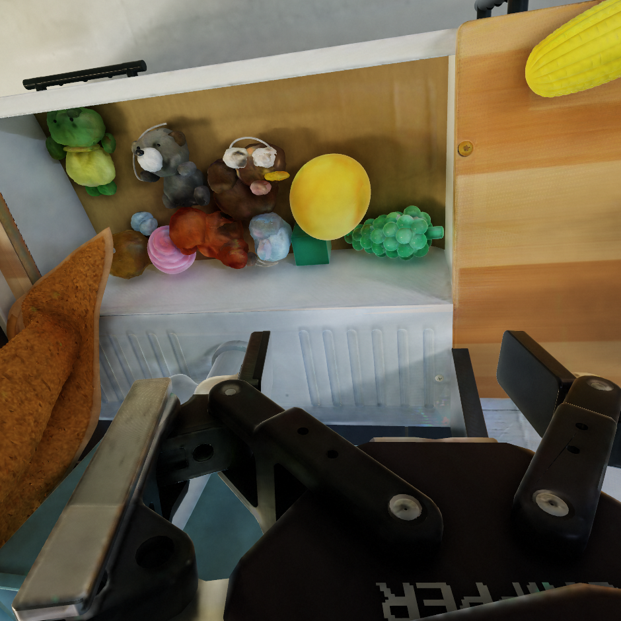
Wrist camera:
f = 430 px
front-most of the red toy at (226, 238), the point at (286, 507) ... The point at (286, 507)
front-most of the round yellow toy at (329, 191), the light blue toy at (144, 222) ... The round yellow toy
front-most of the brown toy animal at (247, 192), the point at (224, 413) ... The point at (224, 413)
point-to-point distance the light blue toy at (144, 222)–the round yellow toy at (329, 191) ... 185 mm
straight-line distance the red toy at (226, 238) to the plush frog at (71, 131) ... 142 mm
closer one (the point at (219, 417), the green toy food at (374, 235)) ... The point at (219, 417)
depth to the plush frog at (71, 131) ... 335 mm
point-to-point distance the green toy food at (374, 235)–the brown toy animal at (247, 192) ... 108 mm
